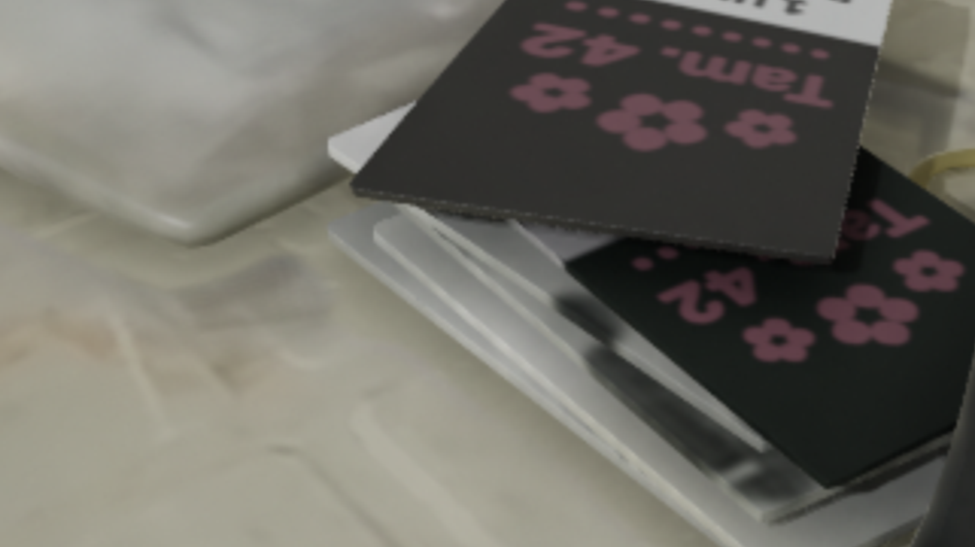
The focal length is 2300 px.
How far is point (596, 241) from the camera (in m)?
0.240
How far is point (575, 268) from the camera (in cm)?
23.6
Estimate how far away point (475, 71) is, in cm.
25.7
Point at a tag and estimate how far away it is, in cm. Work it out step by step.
Position in the image: (745, 25)
Edges: (468, 41), (862, 128)
Size in pixels = sqrt((862 - 468)**2 + (128 - 41)**2) = 403 px
Actual size ~ 4.6 cm
Depth = focal length * actual size / size in pixels = 2300 * 4.6 / 403 = 26.3 cm
